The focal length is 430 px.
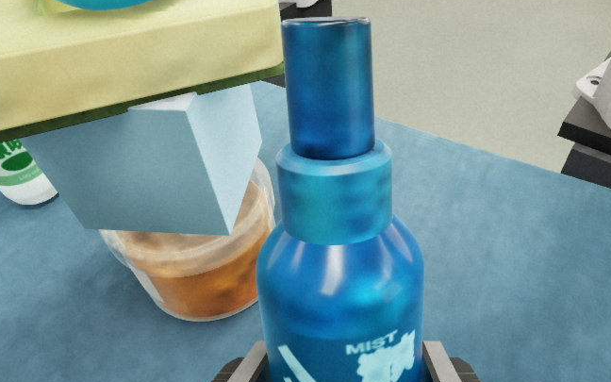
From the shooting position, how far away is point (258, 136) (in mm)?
247

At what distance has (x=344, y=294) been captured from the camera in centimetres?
8.5

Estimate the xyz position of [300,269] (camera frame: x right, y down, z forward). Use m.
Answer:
(-0.001, 0.016, 0.089)

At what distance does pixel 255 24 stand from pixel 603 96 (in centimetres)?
31.2

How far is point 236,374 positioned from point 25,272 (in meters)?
0.238

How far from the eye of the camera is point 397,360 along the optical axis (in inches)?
3.72

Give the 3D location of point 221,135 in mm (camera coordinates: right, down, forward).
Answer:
(-35, -23, 192)

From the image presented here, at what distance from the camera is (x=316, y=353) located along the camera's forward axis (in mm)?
91

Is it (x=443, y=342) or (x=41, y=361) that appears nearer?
(x=443, y=342)

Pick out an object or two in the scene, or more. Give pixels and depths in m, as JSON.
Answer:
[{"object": "blue spray bottle", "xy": [349, 319], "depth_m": 0.086}]

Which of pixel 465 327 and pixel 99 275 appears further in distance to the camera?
pixel 99 275

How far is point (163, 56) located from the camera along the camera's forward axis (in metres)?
0.152

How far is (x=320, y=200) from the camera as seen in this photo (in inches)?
3.33

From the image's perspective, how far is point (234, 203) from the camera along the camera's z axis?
0.210 meters

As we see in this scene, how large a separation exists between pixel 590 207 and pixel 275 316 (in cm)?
27.8

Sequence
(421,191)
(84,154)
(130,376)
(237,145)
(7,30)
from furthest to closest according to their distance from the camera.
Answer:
(421,191) → (130,376) → (237,145) → (84,154) → (7,30)

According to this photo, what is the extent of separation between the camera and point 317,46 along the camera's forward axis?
7.7 centimetres
